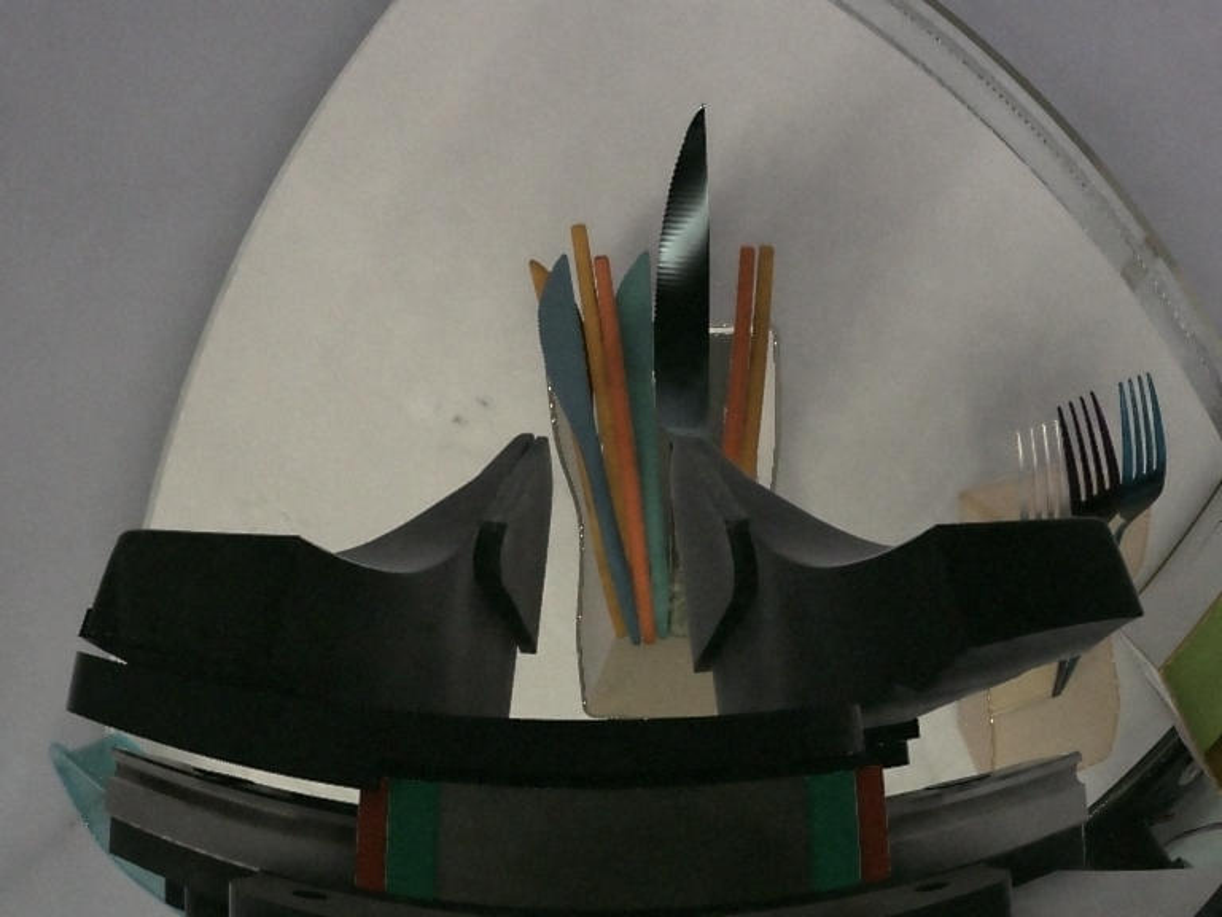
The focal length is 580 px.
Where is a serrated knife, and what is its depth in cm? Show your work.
Position in the image: (684, 271)
Endpoints: (657, 280), (709, 280)
Size in pixels = 709 - 657 = 52 px
Actual size ~ 1.6 cm
Depth = focal length * actual size / size in pixels = 580 * 1.6 / 52 = 17.8 cm
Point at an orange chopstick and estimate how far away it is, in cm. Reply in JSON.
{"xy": [747, 273], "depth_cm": 16.7}
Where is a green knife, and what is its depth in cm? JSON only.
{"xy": [642, 333], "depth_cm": 18.6}
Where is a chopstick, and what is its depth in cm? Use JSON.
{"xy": [762, 343], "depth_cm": 18.0}
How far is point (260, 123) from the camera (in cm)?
23.4
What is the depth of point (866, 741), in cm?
7.2
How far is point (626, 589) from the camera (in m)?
0.254
